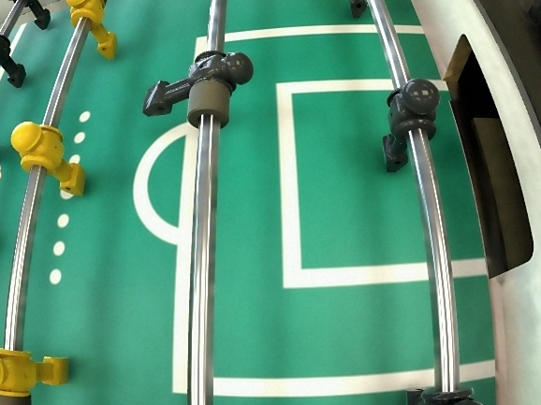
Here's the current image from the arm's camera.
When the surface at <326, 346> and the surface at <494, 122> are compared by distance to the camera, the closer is the surface at <326, 346>.
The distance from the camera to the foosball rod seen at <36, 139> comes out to 25.0 cm.
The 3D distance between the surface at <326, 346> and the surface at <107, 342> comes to 18.7 cm.
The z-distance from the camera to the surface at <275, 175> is 33.1 cm.
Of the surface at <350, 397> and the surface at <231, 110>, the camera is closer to the surface at <350, 397>.
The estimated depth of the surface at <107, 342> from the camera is 28.6 cm.
